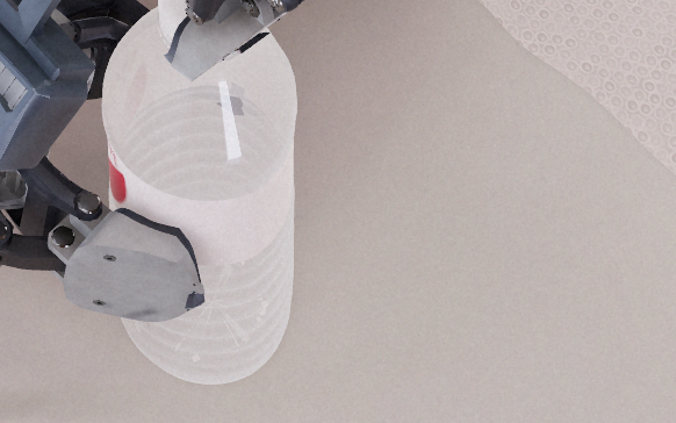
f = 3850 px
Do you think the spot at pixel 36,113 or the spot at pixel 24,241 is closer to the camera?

the spot at pixel 36,113

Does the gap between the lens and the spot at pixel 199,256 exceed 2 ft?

yes

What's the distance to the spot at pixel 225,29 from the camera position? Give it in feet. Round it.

4 ft

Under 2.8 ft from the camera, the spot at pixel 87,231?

no

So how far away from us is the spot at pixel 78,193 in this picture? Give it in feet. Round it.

4 ft

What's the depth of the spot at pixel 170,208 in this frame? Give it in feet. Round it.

4 ft

